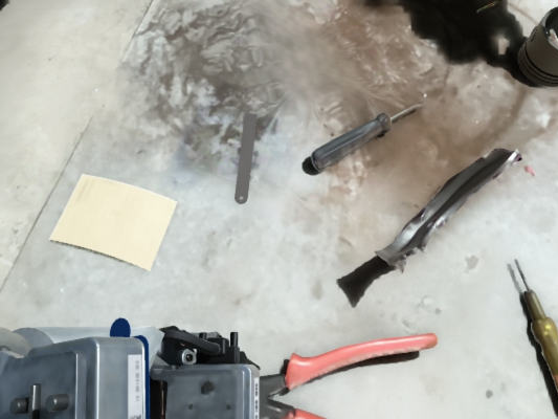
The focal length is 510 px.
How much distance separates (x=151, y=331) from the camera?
0.795ft

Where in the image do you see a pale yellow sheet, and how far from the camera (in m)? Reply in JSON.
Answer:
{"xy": [141, 214], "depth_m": 0.463}

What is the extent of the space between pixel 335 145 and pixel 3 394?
35.3cm

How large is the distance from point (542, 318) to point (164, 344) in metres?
0.315

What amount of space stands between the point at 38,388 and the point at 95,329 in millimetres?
61

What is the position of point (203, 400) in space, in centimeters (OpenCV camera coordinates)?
(-3.9, 9.8, 25.9)

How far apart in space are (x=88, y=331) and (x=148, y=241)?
0.731 feet

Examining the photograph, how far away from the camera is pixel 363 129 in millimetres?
485

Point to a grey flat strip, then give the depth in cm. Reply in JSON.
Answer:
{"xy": [248, 123], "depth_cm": 50.4}

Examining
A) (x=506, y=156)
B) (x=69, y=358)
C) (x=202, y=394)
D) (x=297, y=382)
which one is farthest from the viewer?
(x=506, y=156)

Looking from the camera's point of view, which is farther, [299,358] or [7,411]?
[299,358]

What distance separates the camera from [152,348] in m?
0.244

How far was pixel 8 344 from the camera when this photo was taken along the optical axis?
0.213 metres

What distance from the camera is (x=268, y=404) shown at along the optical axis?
1.305ft

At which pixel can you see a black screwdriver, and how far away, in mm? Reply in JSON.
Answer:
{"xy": [344, 141], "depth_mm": 479}

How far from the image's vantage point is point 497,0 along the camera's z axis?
1.872 feet

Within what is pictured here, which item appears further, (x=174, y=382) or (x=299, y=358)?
(x=299, y=358)

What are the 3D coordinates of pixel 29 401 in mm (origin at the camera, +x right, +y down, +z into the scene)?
(-87, 67, 175)

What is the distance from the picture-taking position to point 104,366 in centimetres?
17.5

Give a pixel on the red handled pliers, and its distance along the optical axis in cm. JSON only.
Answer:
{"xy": [270, 406], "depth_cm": 39.7}

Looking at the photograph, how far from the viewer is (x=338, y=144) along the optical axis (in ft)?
1.567
